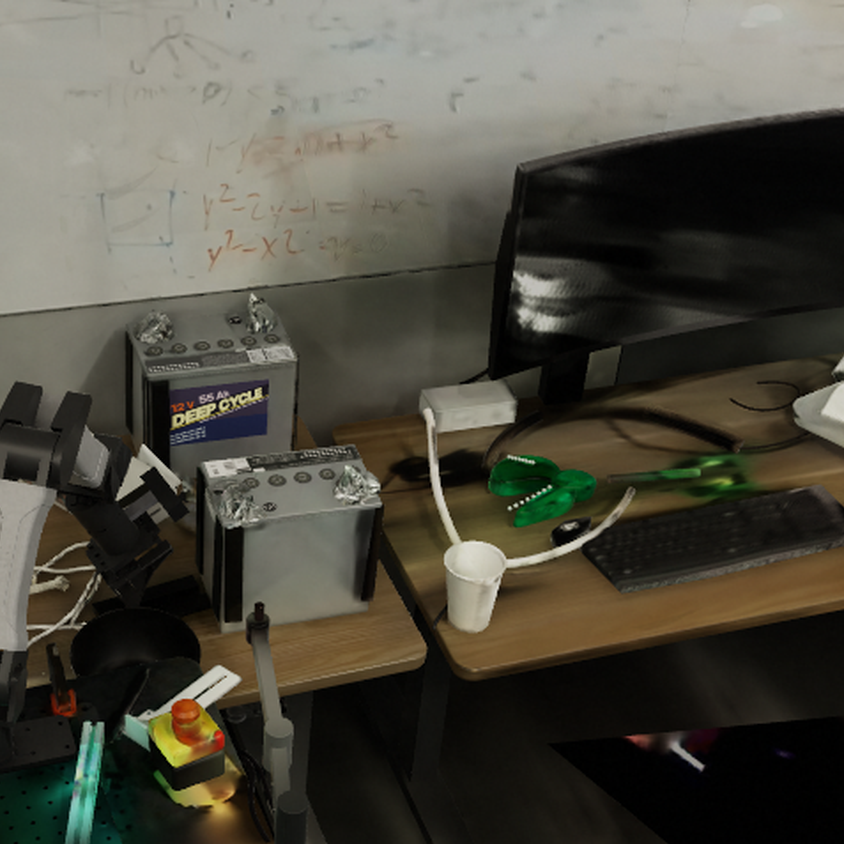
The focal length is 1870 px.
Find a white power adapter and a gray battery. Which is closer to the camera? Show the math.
White power adapter: at (499, 404), depth ≈ 307.2 cm
Gray battery: at (324, 544), depth ≈ 259.7 cm
Compare the depths: 259.7 < 307.2
Closer: gray battery
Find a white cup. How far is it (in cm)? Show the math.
Location: (466, 572)
Edge pixels: (475, 541), (475, 631)
Span in pixels = 631 − 541 = 90 px
Real span ≈ 13.1 cm
Depth = focal length × real span / span in pixels = 1870 × 13.1 / 90 = 272.2 cm
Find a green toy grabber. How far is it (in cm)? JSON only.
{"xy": [558, 487], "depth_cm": 293.2}
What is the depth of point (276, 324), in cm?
287.7
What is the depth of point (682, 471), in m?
3.024
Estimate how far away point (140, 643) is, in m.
2.570
